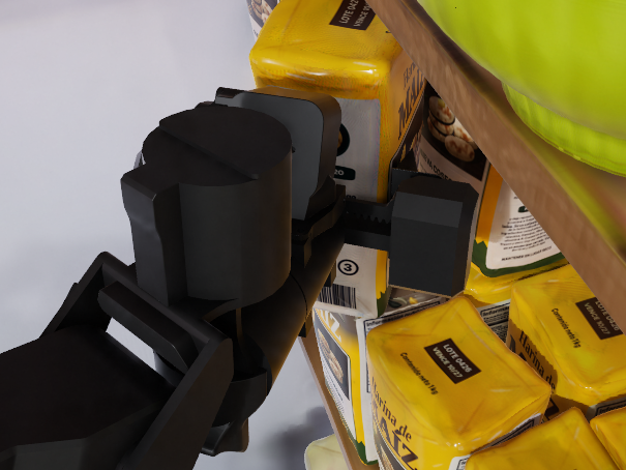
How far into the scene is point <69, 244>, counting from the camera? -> Maybe 83.8 centimetres.
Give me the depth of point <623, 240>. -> Estimated at 23.9 centimetres.
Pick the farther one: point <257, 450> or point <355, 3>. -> That's point <257, 450>.
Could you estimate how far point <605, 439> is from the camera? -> I'd estimate 46.0 centimetres.
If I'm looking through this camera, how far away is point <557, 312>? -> I'd estimate 52.2 centimetres.
